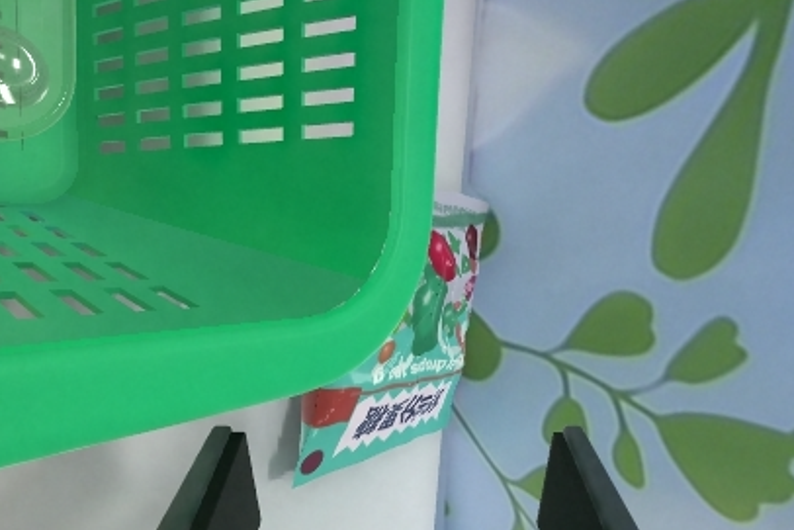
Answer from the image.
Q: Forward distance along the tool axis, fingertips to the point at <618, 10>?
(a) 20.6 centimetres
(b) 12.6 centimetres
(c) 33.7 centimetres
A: a
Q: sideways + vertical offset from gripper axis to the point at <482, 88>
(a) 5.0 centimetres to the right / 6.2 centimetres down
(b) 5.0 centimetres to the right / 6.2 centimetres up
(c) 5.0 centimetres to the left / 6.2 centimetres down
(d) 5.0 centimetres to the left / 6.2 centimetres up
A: b
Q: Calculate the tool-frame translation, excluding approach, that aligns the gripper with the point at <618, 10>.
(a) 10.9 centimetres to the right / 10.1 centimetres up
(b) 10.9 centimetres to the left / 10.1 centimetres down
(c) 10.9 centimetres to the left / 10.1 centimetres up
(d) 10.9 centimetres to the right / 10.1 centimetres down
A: a
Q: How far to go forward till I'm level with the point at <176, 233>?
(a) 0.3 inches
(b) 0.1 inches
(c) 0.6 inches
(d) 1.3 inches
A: d
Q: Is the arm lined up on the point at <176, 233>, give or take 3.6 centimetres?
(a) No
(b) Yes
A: a
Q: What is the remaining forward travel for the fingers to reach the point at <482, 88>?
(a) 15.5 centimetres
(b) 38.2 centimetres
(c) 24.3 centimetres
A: c
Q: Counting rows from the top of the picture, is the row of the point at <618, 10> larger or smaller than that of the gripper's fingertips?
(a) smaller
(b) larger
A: a
